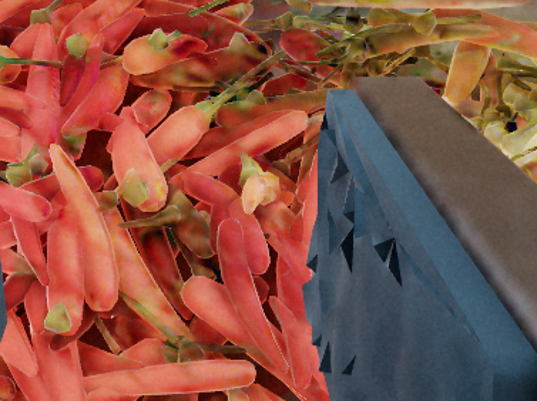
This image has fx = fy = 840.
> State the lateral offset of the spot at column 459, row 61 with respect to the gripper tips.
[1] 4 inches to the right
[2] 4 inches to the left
1
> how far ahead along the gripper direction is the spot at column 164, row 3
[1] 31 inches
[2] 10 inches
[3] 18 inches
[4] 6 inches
2
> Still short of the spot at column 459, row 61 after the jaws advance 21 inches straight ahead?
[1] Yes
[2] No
2
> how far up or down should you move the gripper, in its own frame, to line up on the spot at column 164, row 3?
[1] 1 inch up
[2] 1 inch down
2
